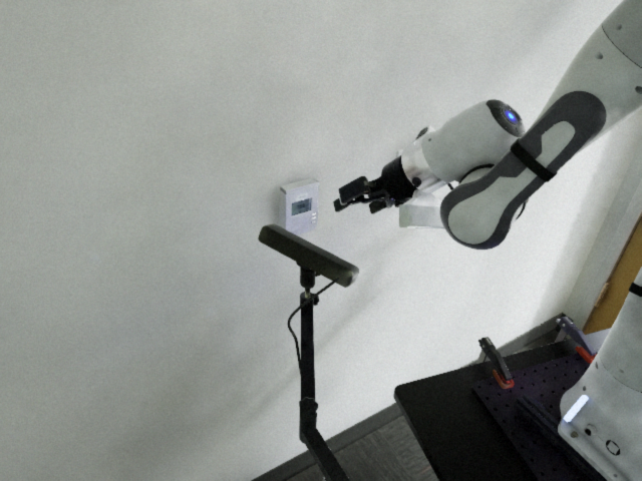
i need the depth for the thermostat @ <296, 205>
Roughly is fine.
The thermostat @ <296, 205> has a depth from the camera of 104cm.
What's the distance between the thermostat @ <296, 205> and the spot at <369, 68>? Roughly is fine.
Measured point to point, the thermostat @ <296, 205> and the spot at <369, 68> are 30cm apart.
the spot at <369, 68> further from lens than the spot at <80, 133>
yes
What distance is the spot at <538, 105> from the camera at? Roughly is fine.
The spot at <538, 105> lies at roughly 134cm from the camera.
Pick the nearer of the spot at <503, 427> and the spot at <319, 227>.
Between the spot at <503, 427> and the spot at <319, 227>, the one that comes first in depth is the spot at <503, 427>.
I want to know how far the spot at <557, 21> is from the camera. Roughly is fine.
Relative to the camera, the spot at <557, 21> sits at a depth of 121cm.
